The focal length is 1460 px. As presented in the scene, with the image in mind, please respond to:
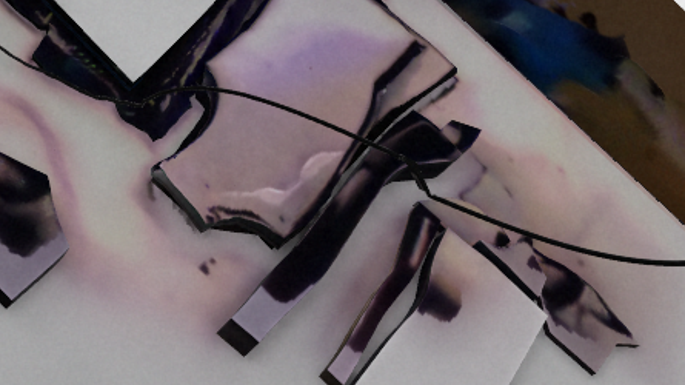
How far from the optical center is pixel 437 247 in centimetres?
265.8

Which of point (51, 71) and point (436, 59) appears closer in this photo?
point (51, 71)

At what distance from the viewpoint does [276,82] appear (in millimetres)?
2660

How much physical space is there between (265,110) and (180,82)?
0.160m

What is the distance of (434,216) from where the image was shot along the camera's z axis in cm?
269.7

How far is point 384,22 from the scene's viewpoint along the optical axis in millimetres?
2835

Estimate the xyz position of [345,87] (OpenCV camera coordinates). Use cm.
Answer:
(0.6, -19.7, 272.3)

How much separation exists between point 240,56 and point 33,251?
558 millimetres

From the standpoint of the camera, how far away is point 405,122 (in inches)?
106.75

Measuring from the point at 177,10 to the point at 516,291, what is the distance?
80.4 cm

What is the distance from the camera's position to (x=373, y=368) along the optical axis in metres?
2.497

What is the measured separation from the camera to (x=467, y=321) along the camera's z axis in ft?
8.575

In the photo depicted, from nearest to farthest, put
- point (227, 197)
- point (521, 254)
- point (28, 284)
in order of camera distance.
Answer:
1. point (28, 284)
2. point (227, 197)
3. point (521, 254)

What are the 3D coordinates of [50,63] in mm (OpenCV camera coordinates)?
(-512, -225, 2540)

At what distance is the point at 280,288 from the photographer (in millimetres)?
2460

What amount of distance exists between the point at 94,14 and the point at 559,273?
0.994 meters

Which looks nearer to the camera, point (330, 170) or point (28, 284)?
point (28, 284)
